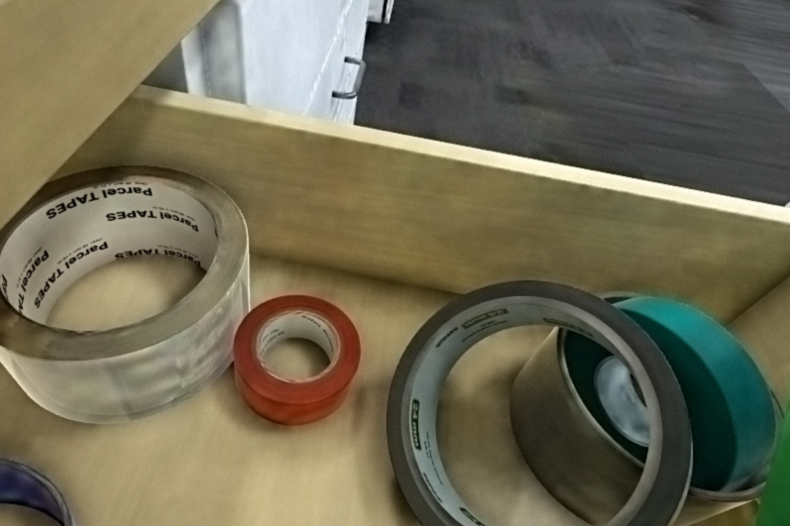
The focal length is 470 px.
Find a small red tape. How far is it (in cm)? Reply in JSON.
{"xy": [315, 398], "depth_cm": 18.2}
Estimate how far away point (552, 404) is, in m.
0.174
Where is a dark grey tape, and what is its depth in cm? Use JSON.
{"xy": [456, 318], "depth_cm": 18.1}
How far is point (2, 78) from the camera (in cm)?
8.5
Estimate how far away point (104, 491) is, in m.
0.169
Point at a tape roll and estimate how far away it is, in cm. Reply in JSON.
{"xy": [558, 409], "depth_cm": 17.0}
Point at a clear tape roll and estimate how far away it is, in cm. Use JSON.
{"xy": [121, 380], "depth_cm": 16.3}
